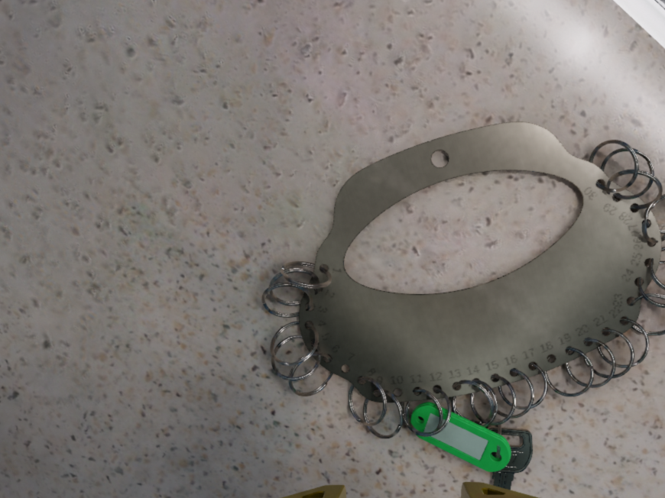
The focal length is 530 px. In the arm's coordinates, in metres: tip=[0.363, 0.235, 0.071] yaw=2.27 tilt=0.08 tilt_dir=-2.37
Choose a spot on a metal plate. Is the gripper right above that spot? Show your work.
Metal plate: at (520, 321)
Going straight down, the gripper lands at: (406, 368)
Gap right in the image ≈ 0.053 m
Gap up in the image ≈ 0.023 m
Image right, in the arm's axes = (cos(yaw), sin(yaw)) = (cos(2.27), sin(2.27)) = (-0.644, 0.765)
Image up, in the arm's axes = (-sin(yaw), cos(yaw)) = (-0.765, -0.644)
Move = gap right × image right + gap up × image up = 0.053 × (-0.644, 0.765) + 0.023 × (-0.765, -0.644) = (-0.052, 0.026) m
Target = tip + move = (0.363, 0.235) + (-0.052, 0.026) = (0.311, 0.261) m
Distance to move = √((-0.052)² + 0.026²) = 0.058 m
Lined up (within 0.02 m)? 0.058 ≥ 0.02, so no
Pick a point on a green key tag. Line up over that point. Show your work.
Green key tag: at (450, 440)
Going straight down, the gripper lands at: (406, 368)
Gap right in the image ≈ 0.021 m
Gap up in the image ≈ -0.034 m
Image right, in the arm's axes = (cos(yaw), sin(yaw)) = (cos(2.27), sin(2.27)) = (-0.644, 0.765)
Image up, in the arm's axes = (-sin(yaw), cos(yaw)) = (-0.765, -0.644)
Move = gap right × image right + gap up × image up = 0.021 × (-0.644, 0.765) + (-0.034) × (-0.765, -0.644) = (0.012, 0.038) m
Target = tip + move = (0.363, 0.235) + (0.012, 0.038) = (0.375, 0.273) m
Distance to move = √(0.012² + 0.038²) = 0.040 m
Lined up before moving (within 0.02 m)? 0.040 ≥ 0.02, so no
